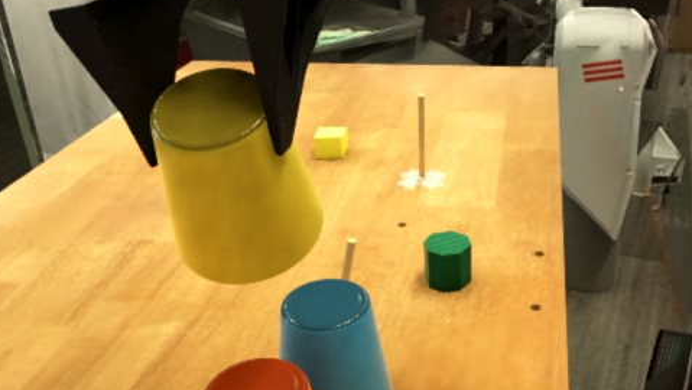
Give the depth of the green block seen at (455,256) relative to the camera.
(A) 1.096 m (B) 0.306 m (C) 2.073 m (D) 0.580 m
(D) 0.580 m
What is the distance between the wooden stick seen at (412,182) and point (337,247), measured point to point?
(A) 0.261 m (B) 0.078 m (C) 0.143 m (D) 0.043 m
(C) 0.143 m
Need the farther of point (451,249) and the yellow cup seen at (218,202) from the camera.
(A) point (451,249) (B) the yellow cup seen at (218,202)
(A) point (451,249)
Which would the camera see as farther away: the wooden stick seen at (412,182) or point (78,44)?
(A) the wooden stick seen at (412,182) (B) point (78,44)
(A) the wooden stick seen at (412,182)
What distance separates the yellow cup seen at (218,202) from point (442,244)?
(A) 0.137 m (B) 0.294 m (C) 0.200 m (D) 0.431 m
(B) 0.294 m
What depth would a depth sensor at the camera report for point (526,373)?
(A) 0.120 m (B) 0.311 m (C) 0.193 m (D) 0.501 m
(D) 0.501 m
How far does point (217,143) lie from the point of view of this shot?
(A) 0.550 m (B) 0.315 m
(B) 0.315 m
